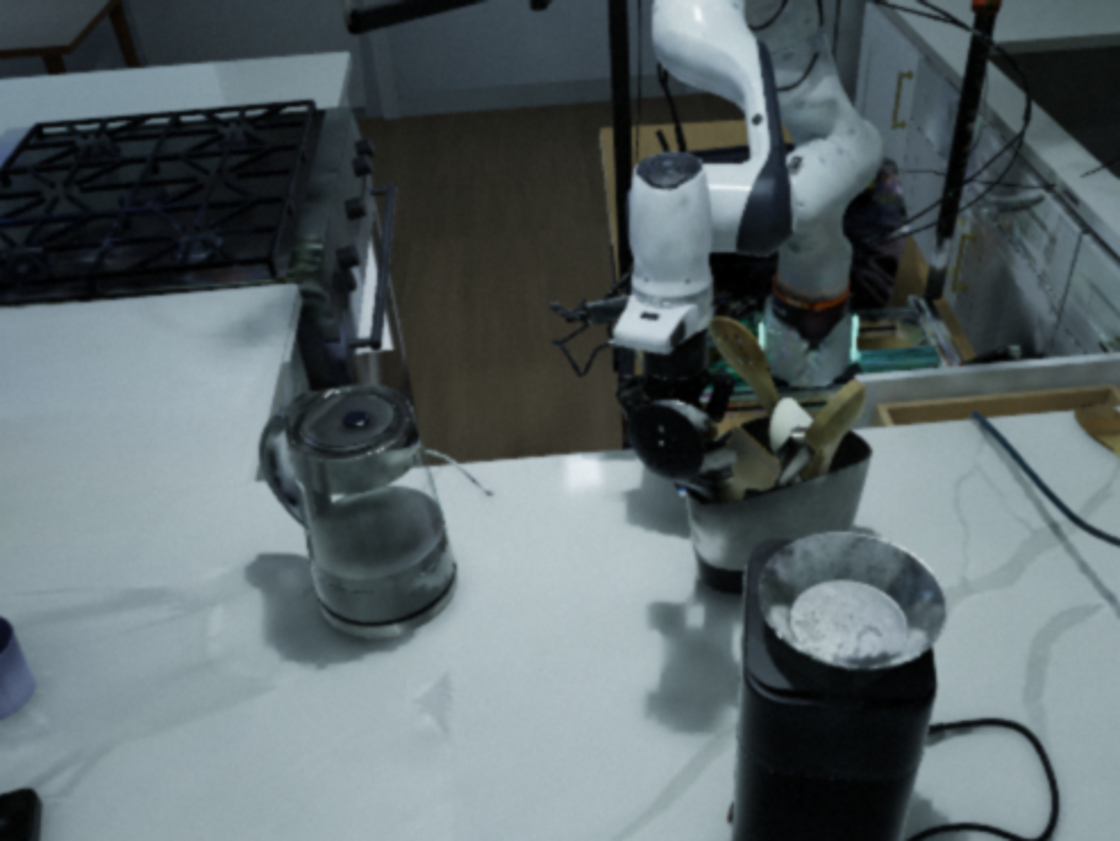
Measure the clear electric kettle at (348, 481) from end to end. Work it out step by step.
Real span ~ 25.4 cm
Edge pixels: (324, 391), (388, 624)
Apparent span = sqrt((388 - 324)**2 + (624 - 391)**2) = 242 px
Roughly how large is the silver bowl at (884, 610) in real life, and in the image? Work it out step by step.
Real span ~ 13.7 cm
Edge pixels: (758, 600), (947, 600)
Apparent span = 947 - 758 = 189 px
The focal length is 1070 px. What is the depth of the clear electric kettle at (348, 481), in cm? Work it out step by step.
Depth = focal length * real span / apparent span = 1070 * 25.4 / 242 = 112.3 cm
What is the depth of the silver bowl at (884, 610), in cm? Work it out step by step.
Depth = focal length * real span / apparent span = 1070 * 13.7 / 189 = 77.6 cm
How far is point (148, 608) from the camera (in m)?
1.201
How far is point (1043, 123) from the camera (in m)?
2.127
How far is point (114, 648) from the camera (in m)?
1.155
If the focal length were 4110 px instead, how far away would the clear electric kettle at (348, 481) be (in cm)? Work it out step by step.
Depth = focal length * real span / apparent span = 4110 * 25.4 / 242 = 431.4 cm
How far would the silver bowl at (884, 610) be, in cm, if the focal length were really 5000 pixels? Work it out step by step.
Depth = focal length * real span / apparent span = 5000 * 13.7 / 189 = 362.4 cm
